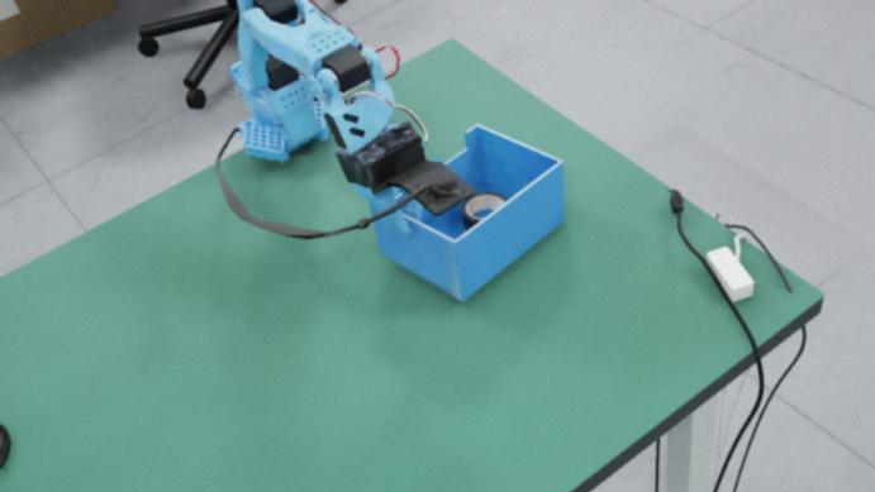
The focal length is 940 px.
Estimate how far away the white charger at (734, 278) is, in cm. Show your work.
Real size ≈ 5.7 cm
Opposite edges: (716, 249), (746, 297)
Size in the image = √((746 - 716)² + (297 - 249)²) = 57 px
Distance = focal length · real size / size in the image = 940 · 5.7 / 57 = 94.0 cm
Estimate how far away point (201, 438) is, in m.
0.873
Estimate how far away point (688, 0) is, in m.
2.628
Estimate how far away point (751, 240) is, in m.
1.980
